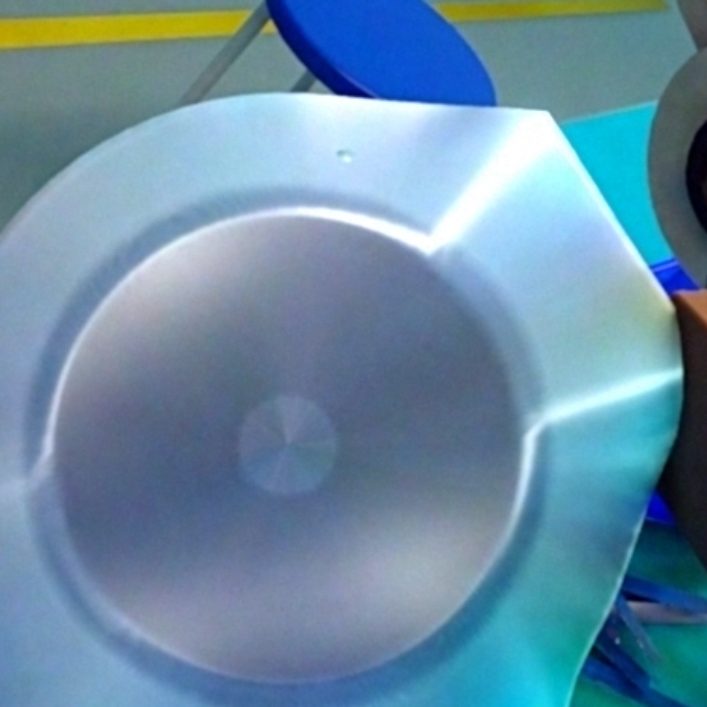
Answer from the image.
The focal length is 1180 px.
Question: Could you check which is nearer to the camera, the spot at (642, 158) or the narrow flat strip at (615, 677)?
Answer: The narrow flat strip at (615, 677) is nearer the lens.

Question: Say the depth of the spot at (340, 119).
Answer: Roughly 8.1 cm.

Question: I'd like the distance from the camera to the spot at (369, 105).
Answer: It's about 8.2 cm away.

Question: The spot at (569, 543) is how far from the camera?
Answer: Maybe 7.9 cm.

Question: Tell me the distance from the viewpoint to the spot at (102, 590).
Answer: Somewhere near 7.5 cm.

Question: Along the viewing direction, how far away is the spot at (211, 575)?
Answer: About 7.5 cm from the camera.

